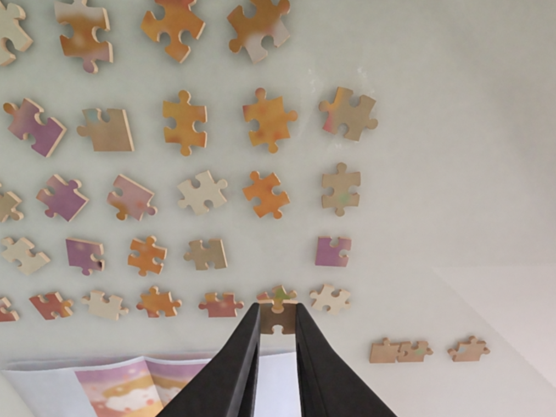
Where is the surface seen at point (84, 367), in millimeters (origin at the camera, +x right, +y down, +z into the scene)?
(-129, 106, 151)

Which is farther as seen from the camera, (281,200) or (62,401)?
(62,401)

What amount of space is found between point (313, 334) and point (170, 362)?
5.12 inches

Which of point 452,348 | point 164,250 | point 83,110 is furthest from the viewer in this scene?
point 452,348

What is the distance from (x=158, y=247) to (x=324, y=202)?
0.301 feet

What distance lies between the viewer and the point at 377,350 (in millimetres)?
149

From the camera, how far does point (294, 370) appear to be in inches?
6.17

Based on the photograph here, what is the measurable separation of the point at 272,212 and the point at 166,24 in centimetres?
8.6

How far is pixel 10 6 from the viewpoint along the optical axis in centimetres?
8.3

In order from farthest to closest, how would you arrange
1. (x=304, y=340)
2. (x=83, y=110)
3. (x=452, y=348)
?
(x=452, y=348) → (x=83, y=110) → (x=304, y=340)

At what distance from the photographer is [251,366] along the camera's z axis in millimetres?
83

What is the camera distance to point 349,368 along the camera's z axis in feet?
0.185

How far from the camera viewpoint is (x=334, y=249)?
0.396 feet

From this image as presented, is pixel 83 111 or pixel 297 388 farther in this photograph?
pixel 297 388

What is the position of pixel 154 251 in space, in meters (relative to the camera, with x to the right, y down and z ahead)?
(-0.067, 0.023, 0.121)

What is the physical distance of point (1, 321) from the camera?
0.460 ft

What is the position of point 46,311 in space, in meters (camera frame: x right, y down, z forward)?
(-0.141, 0.063, 0.137)

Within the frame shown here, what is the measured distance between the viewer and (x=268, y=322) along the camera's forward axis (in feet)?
0.327

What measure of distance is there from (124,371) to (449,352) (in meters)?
0.221

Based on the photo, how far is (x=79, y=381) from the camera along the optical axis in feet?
0.510

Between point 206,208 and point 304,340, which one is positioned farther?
point 206,208

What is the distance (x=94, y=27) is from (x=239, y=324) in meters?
0.124

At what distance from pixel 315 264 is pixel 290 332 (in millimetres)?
37
